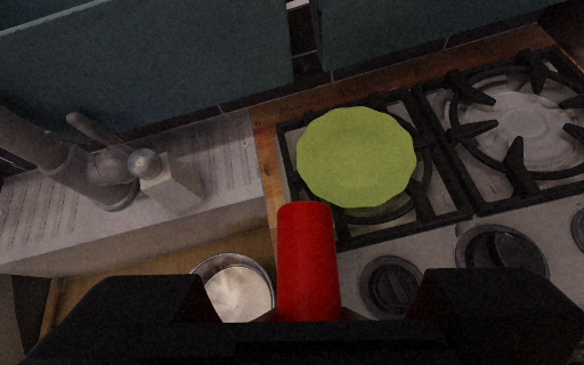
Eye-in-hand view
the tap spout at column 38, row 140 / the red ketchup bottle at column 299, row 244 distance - 22.3 cm
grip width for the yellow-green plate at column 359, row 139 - 9.7 cm
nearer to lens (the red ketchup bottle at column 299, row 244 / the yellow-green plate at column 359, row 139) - the red ketchup bottle
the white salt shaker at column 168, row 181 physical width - 4.1 cm
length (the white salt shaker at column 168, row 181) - 7.8 cm
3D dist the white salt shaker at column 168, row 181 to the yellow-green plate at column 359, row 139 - 16.9 cm
